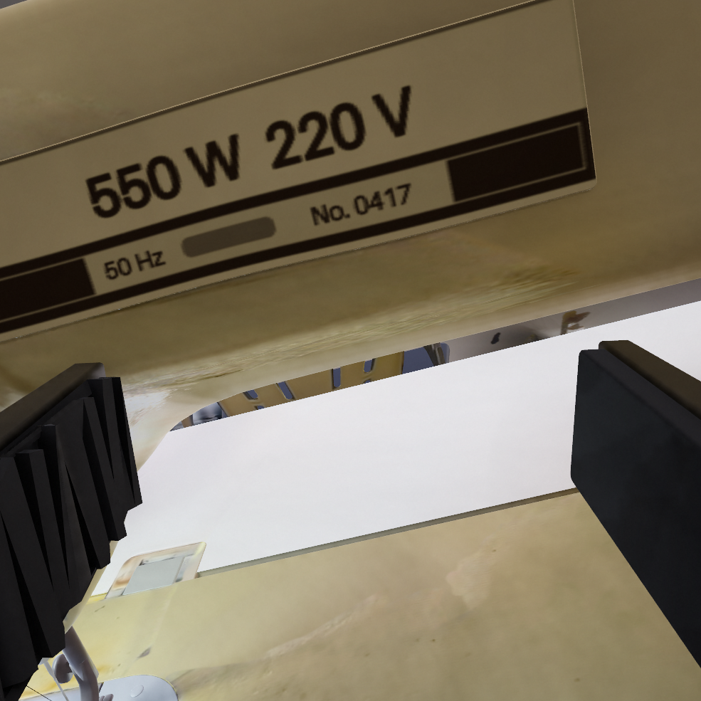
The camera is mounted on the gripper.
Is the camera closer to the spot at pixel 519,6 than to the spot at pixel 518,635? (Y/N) Y
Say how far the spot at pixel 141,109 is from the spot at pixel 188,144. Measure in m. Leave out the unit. 0.011
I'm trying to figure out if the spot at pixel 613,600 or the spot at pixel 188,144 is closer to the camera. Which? spot at pixel 188,144
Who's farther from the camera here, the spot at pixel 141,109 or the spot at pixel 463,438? spot at pixel 463,438
